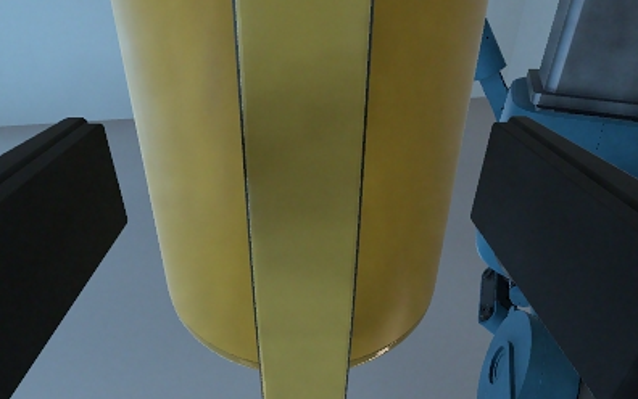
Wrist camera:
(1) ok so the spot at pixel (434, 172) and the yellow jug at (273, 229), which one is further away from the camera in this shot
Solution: spot at pixel (434, 172)
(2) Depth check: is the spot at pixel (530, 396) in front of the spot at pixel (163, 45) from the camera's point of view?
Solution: no
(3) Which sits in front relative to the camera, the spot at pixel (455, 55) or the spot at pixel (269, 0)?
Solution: spot at pixel (269, 0)
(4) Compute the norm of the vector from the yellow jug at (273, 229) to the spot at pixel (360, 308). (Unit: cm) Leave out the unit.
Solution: 9.3
